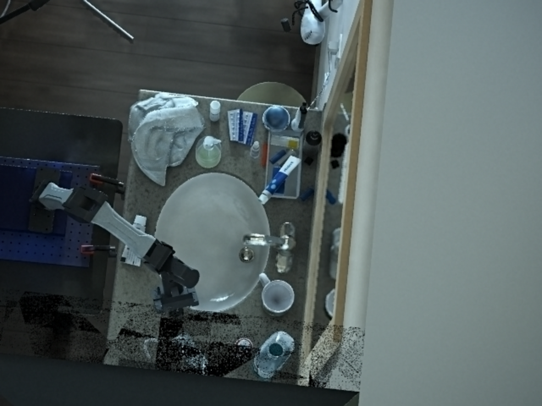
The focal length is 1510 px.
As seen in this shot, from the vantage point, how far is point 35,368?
9.664ft

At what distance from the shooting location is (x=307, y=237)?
4469 millimetres

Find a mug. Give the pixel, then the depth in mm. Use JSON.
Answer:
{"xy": [273, 303], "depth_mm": 4388}

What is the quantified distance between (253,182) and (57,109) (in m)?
1.18

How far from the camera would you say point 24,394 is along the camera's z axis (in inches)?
138.24

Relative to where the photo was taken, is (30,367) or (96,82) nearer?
(30,367)

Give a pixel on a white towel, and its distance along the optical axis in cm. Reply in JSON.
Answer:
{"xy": [161, 121], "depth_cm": 441.6}

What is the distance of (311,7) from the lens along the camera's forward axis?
4.55m

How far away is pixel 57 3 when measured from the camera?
5.48 metres

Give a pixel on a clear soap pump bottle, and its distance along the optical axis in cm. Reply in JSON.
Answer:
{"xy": [208, 156], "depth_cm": 439.0}

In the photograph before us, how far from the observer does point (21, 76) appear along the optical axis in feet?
17.76

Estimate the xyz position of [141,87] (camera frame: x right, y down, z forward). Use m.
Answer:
(-0.466, -0.417, 5.430)

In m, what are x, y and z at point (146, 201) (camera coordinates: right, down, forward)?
(-0.368, -0.004, 4.466)

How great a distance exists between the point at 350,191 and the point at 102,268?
54.76 inches

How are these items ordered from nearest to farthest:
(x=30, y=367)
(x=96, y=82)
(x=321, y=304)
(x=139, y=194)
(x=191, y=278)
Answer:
(x=30, y=367)
(x=321, y=304)
(x=191, y=278)
(x=139, y=194)
(x=96, y=82)

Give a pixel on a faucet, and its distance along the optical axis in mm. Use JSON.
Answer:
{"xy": [285, 233], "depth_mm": 4453}

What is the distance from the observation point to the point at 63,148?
15.125 ft

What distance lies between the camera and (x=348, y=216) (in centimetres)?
332.7

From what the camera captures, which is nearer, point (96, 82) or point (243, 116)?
point (243, 116)

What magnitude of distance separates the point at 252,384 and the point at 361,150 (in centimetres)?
69.7

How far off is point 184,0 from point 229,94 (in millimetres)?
395
